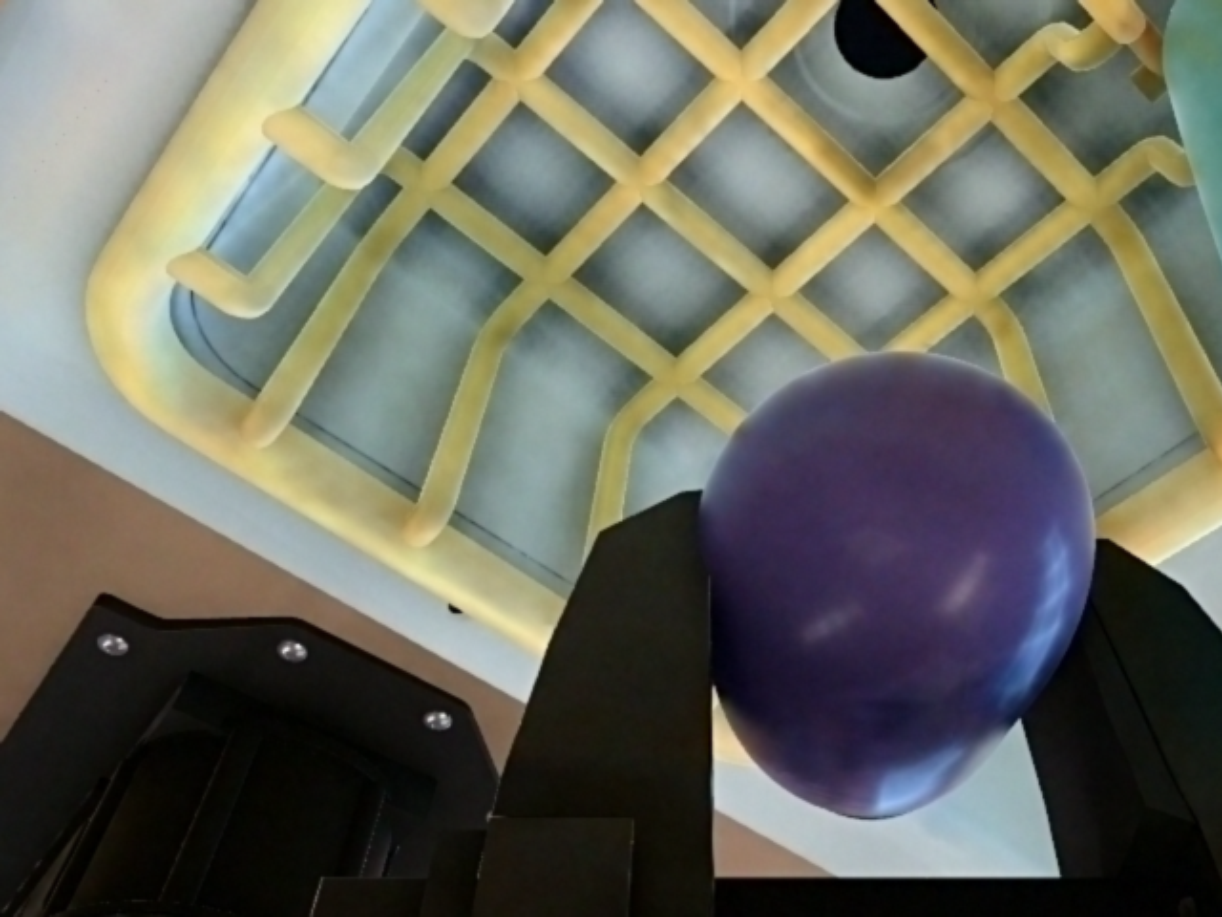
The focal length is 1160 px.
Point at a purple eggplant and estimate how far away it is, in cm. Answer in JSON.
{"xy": [888, 585], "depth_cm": 9.7}
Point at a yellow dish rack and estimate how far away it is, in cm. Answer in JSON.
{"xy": [252, 119], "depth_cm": 12.8}
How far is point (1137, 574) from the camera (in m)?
0.119
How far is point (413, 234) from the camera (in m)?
0.205
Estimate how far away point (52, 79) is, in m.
0.134
